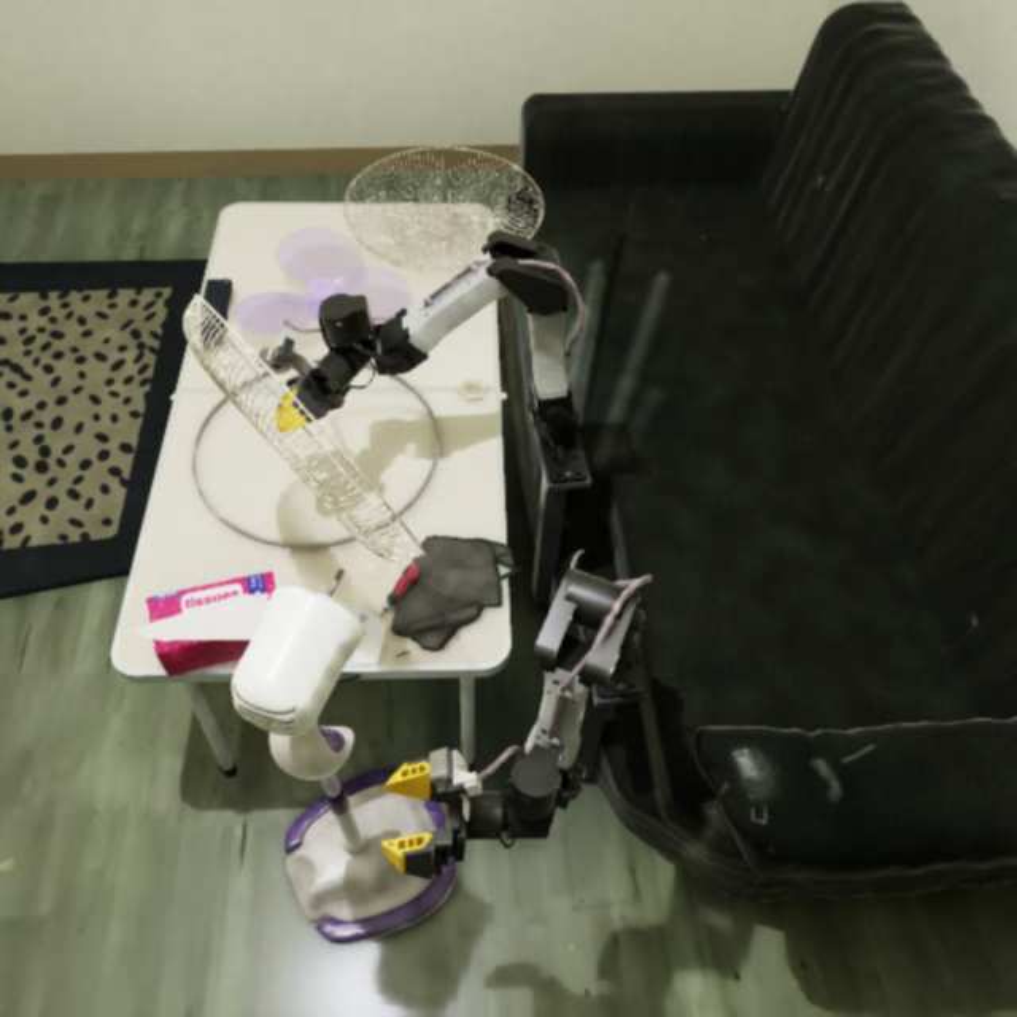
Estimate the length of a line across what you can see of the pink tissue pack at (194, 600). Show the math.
Physical size ≈ 19.6 cm
Edge pixels: (148, 610), (279, 582)
Apparent size = √((279 - 148)² + (610 - 582)²) = 134 px
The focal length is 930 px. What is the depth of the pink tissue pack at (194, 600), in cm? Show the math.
Distance from the camera = focal length · physical size / apparent size = 930 · 19.6 / 134 = 136.0 cm
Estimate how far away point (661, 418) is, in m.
1.981
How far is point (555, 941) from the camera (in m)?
1.711
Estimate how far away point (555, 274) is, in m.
1.373
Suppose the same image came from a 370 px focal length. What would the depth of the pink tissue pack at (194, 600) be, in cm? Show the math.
Distance from the camera = focal length · physical size / apparent size = 370 · 19.6 / 134 = 54.1 cm
